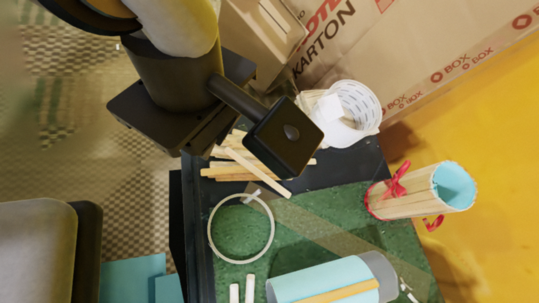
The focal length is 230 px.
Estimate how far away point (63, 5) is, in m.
0.073
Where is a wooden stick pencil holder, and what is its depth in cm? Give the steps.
Pixel: (401, 194)
Edge pixels: (383, 220), (463, 166)
Apparent size = √((463 − 383)² + (220 − 166)²) = 97 px
Real size ≈ 14.0 cm
Depth = focal length × real size ÷ apparent size = 230 × 14.0 ÷ 97 = 33.2 cm
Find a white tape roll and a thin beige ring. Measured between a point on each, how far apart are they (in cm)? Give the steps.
White tape roll: pixel (327, 112), depth ≈ 33.3 cm
Thin beige ring: pixel (223, 200), depth ≈ 33.6 cm
Offset in the image plane ≈ 19.6 cm
Depth offset = 33.6 − 33.3 = 0.3 cm
Distance = √(offset in the image plane² + depth offset²) = √(19.6² + 0.3²) = 19.6 cm
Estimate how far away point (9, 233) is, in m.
0.296
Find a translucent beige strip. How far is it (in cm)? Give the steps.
Pixel: (313, 226)
Edge pixels: (332, 252), (344, 229)
Apparent size = √((344 − 332)² + (252 − 229)²) = 26 px
Real size ≈ 4.0 cm
Depth = focal length × real size ÷ apparent size = 230 × 4.0 ÷ 26 = 35.4 cm
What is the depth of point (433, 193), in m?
0.285
